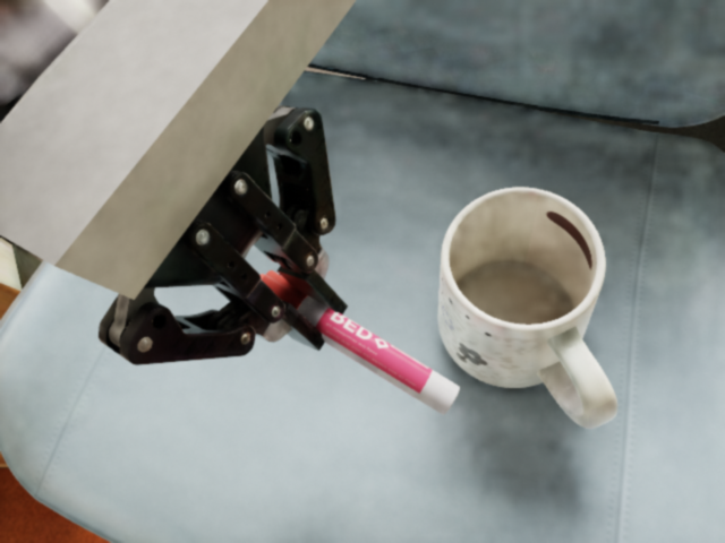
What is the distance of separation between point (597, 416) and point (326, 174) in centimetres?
18.5

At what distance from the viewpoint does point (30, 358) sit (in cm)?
38.2

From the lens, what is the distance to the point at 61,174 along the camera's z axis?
112mm

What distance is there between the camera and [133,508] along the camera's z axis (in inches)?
15.00

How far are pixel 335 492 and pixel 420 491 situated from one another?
5.4 centimetres

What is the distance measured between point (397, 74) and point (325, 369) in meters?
0.265

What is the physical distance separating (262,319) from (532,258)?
0.218 m

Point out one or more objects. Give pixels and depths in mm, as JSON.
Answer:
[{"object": "white mug", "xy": [506, 319], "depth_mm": 406}, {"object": "marker", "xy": [426, 384], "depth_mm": 290}]

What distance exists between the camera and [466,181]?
1.495 ft

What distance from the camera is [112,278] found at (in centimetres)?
11.6

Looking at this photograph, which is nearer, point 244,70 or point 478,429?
point 244,70

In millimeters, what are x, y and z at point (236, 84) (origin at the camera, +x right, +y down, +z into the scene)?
(-27, -40, 124)

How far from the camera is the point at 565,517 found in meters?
0.347

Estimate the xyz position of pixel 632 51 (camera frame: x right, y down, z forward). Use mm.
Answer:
(195, -159, 420)

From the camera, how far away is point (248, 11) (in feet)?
0.402

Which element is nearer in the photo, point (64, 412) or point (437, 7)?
point (64, 412)

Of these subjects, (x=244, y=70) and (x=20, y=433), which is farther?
(x=20, y=433)

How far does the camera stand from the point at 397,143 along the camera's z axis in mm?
475
